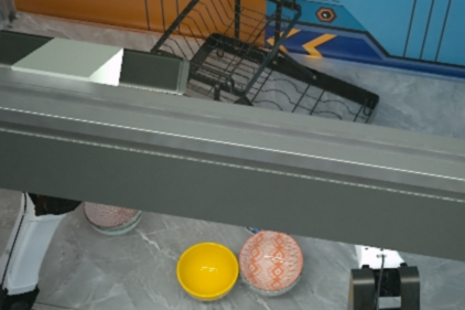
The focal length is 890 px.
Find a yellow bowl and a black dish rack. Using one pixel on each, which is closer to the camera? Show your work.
Yellow bowl: at (205, 282), depth ≈ 164.9 cm
Black dish rack: at (300, 75), depth ≈ 194.8 cm
Comparison: 164.9 < 194.8
Closer to the camera: yellow bowl
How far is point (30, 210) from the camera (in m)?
1.368
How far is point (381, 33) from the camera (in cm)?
198.7
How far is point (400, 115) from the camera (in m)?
1.941
